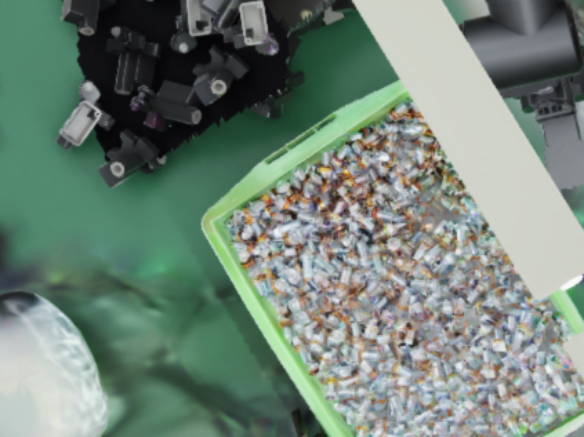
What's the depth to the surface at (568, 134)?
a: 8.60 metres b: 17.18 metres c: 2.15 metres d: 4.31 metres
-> d
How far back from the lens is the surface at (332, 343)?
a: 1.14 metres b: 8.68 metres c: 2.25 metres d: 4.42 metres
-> d
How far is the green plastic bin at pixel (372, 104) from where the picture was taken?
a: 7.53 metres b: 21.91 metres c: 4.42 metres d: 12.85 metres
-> c
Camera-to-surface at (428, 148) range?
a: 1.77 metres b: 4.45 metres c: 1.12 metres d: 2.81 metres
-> b
